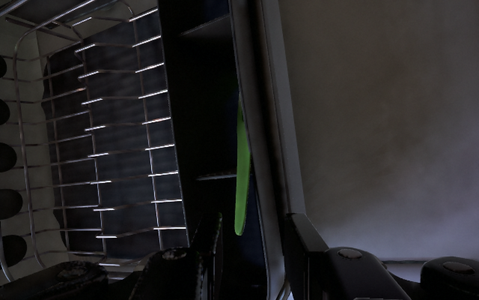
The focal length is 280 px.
Q1. sideways and vertical correction to aim the gripper at the green knife, in cm?
A1. left by 0.5 centimeters, up by 0.5 centimeters

Q2. Verify: TCP axis passes within 5 centimeters of the surface at (x=194, y=34).
A2. no

Q3. The surface at (x=418, y=63) is to the right of the end effector, true?
A3. yes

Q4. What move in the plane at right angles to the fingers makes the tool tip face the surface at (x=352, y=118) head-on, in cm?
A4. right by 10.6 centimeters, up by 5.5 centimeters

Q5. Is the fingertip distance to the grey dish drying rack at (x=101, y=167) shorter than 80 centimeters?
A5. yes

